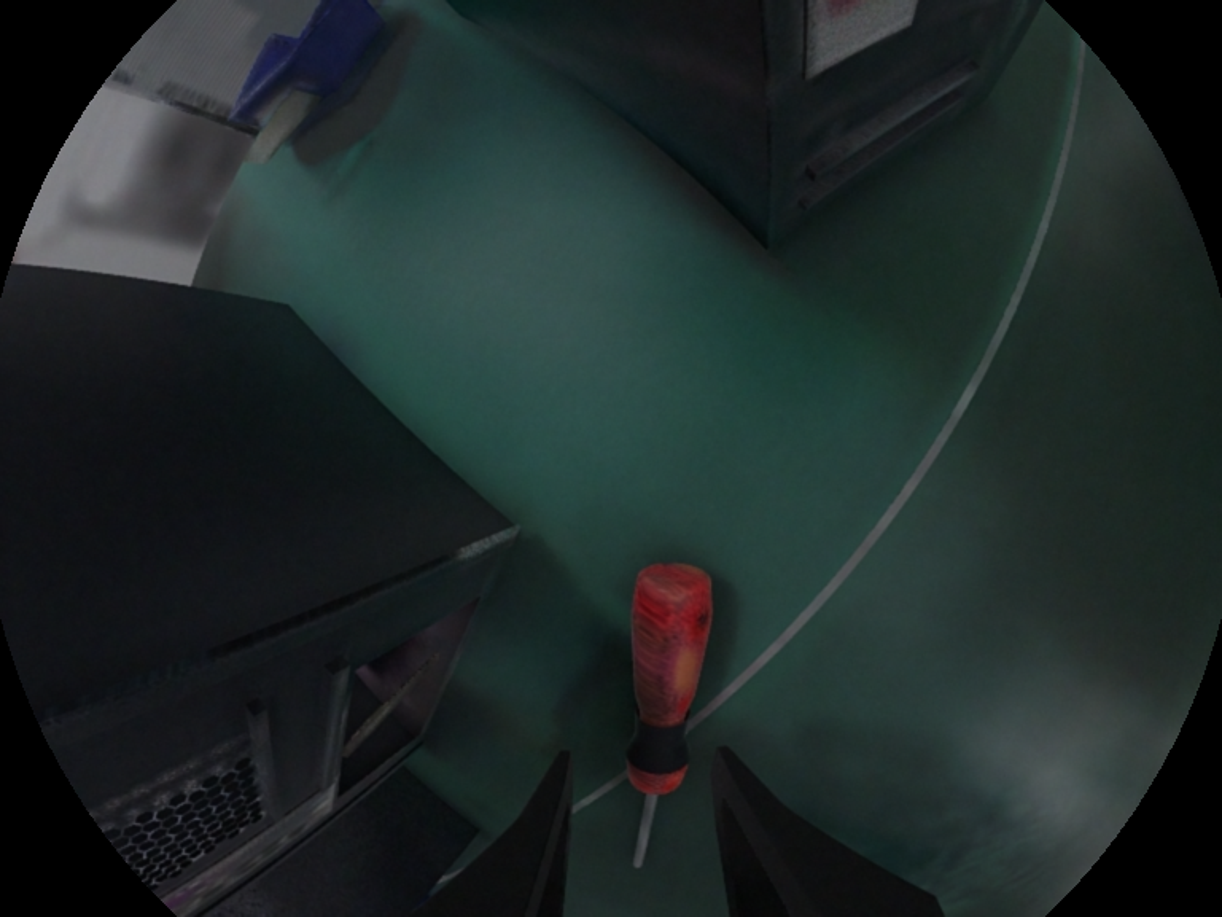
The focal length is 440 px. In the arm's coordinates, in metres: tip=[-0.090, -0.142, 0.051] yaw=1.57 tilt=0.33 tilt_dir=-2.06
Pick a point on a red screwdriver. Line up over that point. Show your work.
Red screwdriver: at (664, 645)
Where the gripper would land: (669, 685)
Error right in the image ≈ -0.002 m
Error up in the image ≈ 0.018 m
Image right, in the arm's axes = (cos(yaw), sin(yaw)) = (cos(1.57), sin(1.57)) = (0.001, 1.000)
Image up, in the arm's axes = (-sin(yaw), cos(yaw)) = (-1.000, 0.001)
Move = error right × image right + error up × image up = -0.002 × (0.001, 1.000) + 0.018 × (-1.000, 0.001) = (-0.018, -0.002) m
New position = tip + move = (-0.090, -0.142) + (-0.018, -0.002) = (-0.108, -0.144) m
Distance to move = √((-0.018)² + (-0.002)²) = 0.018 m
Lined up already (within 0.02 m)? 0.018 < 0.02, so yes
